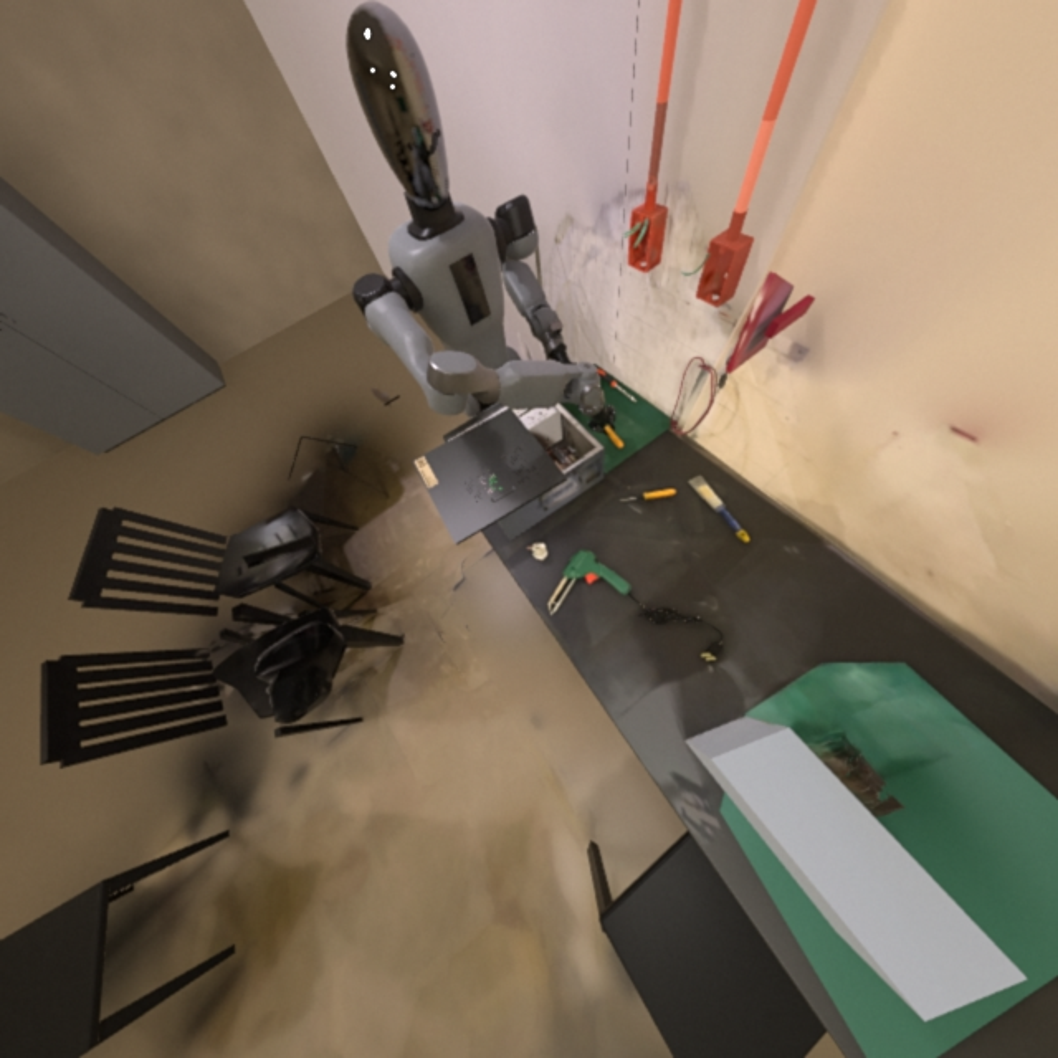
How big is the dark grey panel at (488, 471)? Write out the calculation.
True span ≈ 36.4 cm
Edges: (433, 504), (538, 442)
Span in pixels = √((538 - 433)² + (504 - 442)²) = 122 px
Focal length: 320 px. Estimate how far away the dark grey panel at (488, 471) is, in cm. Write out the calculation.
Depth = focal length × true span / span in pixels = 320 × 36.4 / 122 = 95.5 cm
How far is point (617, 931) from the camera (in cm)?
89.2
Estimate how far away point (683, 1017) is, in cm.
81.3
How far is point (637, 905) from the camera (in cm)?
90.7
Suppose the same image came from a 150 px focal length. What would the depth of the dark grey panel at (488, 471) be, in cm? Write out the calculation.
Depth = focal length × true span / span in pixels = 150 × 36.4 / 122 = 44.8 cm
